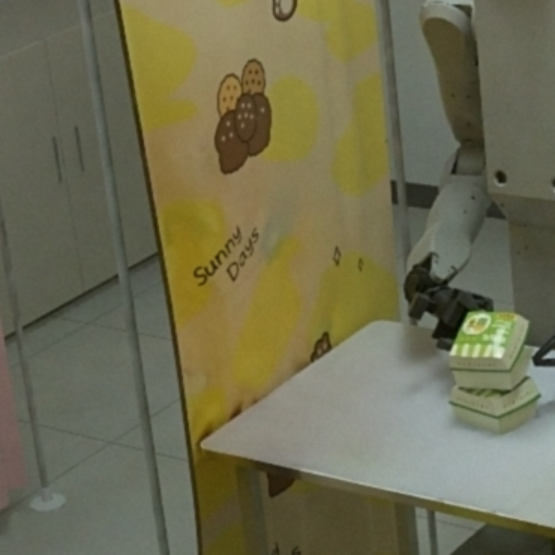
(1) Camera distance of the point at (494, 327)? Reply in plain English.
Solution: Estimated at 12.0 feet.
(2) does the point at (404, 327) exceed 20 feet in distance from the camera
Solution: no
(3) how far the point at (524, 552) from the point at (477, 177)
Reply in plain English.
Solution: About 2.5 feet apart.
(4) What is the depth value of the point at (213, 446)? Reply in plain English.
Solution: About 12.3 feet from the camera.
